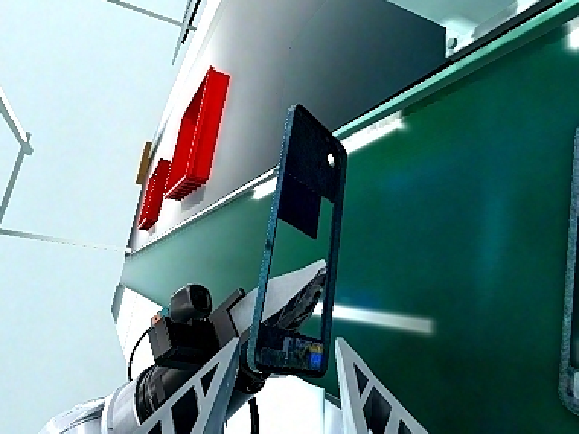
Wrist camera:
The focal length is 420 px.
1. How much distance separates the camera from the spot at (412, 149)?
[a] 655 mm
[b] 410 mm
b
2. Does the spot at (406, 399) lie beyond 800 mm of the camera?
[a] Yes
[b] No
b
3. Please verify whether the lens is less than 100 mm from the spot at (566, 113).
[a] No
[b] Yes
a
4. depth of the spot at (517, 370)
[a] 276 mm
[b] 438 mm
a
